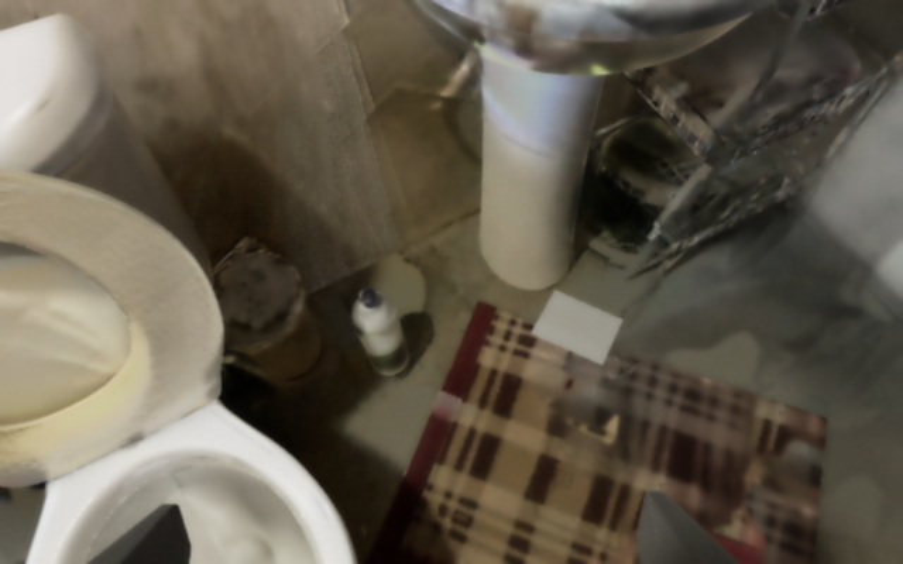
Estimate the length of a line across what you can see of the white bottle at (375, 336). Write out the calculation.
Actual span ≈ 7.4 cm
Endpoints: (361, 342), (401, 327)
Apparent span = √((401 − 361)² + (342 − 327)²) = 43 px
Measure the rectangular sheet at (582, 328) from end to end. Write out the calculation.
Actual span ≈ 14.8 cm
Endpoints: (543, 311), (612, 342)
Apparent span = √((612 − 543)² + (342 − 311)²) = 76 px
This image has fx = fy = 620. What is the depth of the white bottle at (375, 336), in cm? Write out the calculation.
Depth = focal length × actual span ÷ apparent span = 620 × 7.4 ÷ 43 = 106.7 cm
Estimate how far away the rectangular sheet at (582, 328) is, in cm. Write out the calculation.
Depth = focal length × actual span ÷ apparent span = 620 × 14.8 ÷ 76 = 120.7 cm
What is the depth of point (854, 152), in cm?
115.6
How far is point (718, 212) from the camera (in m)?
1.212
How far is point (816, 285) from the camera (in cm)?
127.0
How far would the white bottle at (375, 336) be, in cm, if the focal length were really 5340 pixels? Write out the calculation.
Depth = focal length × actual span ÷ apparent span = 5340 × 7.4 ÷ 43 = 919.0 cm
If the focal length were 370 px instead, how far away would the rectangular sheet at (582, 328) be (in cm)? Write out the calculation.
Depth = focal length × actual span ÷ apparent span = 370 × 14.8 ÷ 76 = 72.1 cm
